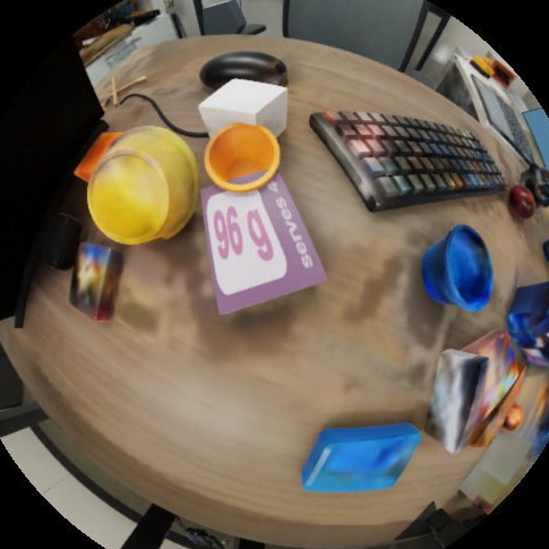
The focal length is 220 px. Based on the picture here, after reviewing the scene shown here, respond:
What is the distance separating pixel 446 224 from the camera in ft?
0.589

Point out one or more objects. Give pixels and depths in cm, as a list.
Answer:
- black keyboard [395, 149]: 16.3 cm
- yellow container [153, 206]: 12.2 cm
- blue case [357, 464]: 12.1 cm
- small multicoloured package [104, 268]: 15.7 cm
- blue cup [457, 262]: 16.7 cm
- purple box [259, 262]: 13.8 cm

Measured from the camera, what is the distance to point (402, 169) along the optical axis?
16.1cm

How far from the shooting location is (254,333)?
16.7 cm

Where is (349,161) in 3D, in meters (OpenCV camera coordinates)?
(0.066, -0.101, 0.170)

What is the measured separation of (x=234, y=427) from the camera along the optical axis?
0.155 m

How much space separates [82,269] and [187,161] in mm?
150

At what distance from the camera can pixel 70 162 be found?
184 millimetres

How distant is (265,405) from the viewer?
0.158 meters

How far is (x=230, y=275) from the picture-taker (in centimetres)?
13.7

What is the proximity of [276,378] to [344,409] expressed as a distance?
0.218 feet

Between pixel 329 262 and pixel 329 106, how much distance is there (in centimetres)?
19.4

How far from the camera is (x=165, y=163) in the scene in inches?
4.39

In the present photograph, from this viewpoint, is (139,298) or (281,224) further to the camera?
(139,298)

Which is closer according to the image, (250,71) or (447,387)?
(447,387)

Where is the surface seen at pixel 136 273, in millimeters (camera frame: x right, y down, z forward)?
(-129, -2, 176)

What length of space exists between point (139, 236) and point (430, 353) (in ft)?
0.868
